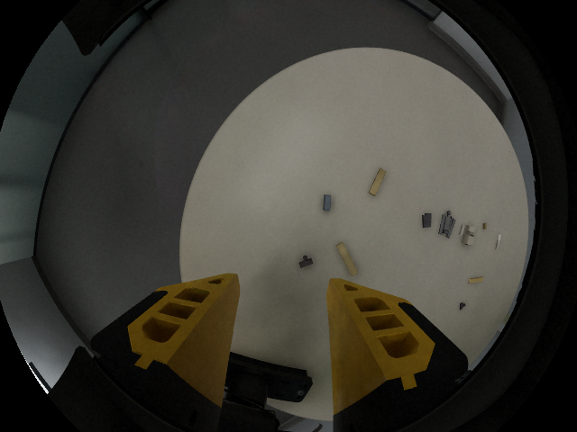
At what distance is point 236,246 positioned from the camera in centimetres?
27.5

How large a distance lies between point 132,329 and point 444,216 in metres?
0.377

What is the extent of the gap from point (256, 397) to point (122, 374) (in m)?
0.282

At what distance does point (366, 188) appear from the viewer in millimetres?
271

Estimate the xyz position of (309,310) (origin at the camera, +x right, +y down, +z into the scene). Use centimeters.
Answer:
(3.1, 13.9, 28.1)

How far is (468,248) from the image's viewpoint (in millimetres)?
277

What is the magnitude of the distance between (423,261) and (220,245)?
0.312 metres

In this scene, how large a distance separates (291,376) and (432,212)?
13.51 inches

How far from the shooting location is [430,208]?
0.273 meters

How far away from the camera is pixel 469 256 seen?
27.8cm

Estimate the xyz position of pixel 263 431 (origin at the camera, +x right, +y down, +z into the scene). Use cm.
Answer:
(-2.7, 23.9, 13.8)

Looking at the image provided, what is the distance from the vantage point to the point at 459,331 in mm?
287

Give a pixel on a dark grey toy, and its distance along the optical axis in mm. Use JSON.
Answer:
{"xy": [448, 223], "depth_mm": 269}

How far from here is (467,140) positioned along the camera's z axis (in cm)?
26.6

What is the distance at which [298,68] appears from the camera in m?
0.261

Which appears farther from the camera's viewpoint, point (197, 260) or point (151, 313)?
point (197, 260)

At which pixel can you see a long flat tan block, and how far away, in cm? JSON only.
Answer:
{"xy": [354, 271], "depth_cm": 27.3}

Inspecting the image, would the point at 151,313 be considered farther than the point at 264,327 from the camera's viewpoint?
No
